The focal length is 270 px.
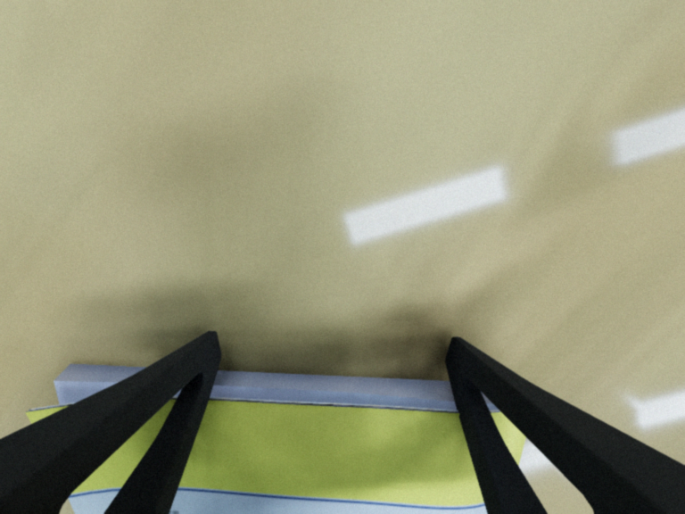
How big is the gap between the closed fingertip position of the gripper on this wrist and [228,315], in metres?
0.04

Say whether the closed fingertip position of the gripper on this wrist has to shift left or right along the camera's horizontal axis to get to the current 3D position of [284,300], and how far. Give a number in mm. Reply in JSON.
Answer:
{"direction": "left", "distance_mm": 20}

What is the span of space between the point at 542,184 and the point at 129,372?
176 millimetres

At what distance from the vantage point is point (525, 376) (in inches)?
4.56

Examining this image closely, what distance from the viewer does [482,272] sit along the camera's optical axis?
0.344 feet

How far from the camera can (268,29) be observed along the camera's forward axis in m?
0.09

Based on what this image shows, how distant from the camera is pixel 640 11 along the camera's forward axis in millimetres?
84

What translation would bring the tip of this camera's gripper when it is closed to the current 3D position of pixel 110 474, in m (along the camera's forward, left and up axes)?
(0.001, 0.091, -0.052)

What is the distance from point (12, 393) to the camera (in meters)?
0.12

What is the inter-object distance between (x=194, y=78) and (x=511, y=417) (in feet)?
0.46

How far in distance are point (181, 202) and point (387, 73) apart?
84 millimetres

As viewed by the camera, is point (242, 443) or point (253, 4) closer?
point (253, 4)

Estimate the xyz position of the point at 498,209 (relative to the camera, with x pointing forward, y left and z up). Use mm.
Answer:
(99, -57, 17)

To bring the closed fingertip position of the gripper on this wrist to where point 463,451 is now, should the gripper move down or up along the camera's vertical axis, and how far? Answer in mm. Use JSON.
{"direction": "down", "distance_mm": 39}

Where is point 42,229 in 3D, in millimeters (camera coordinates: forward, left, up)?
(102, 113, 10)

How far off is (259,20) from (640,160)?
0.448 feet

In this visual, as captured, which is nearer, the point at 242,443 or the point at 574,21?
the point at 574,21

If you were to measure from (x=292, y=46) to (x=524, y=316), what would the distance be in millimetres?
129

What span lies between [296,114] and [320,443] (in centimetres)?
12.1

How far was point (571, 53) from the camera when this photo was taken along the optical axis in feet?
0.28

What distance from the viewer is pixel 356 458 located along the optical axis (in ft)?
0.35

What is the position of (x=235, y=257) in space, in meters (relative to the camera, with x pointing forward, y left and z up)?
(0.104, 0.041, 0.000)

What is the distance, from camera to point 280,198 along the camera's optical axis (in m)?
0.10

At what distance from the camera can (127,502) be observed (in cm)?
7.4
